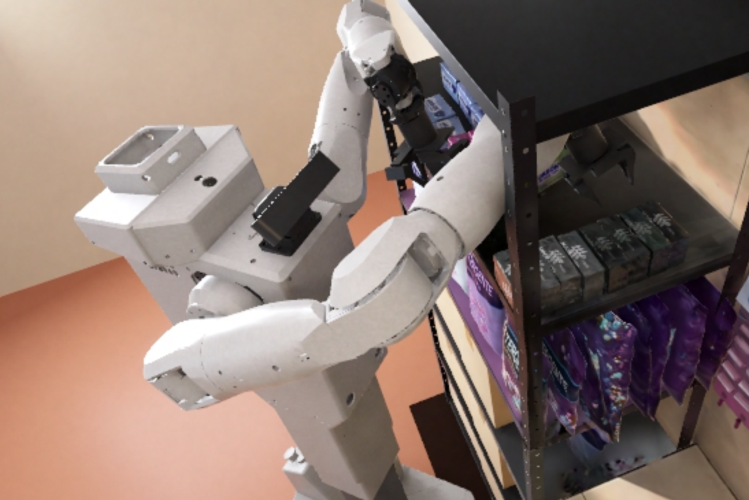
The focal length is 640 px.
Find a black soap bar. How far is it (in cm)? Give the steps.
Position in the image: (677, 243)
Opposite edges: (652, 200), (683, 262)
Apparent size = √((683 − 652)² + (262 − 200)²) = 69 px
Physical size ≈ 11.6 cm
Depth = focal length × physical size ÷ apparent size = 640 × 11.6 ÷ 69 = 107.6 cm
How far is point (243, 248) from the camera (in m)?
1.016
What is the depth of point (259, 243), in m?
1.020
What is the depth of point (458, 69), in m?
0.852
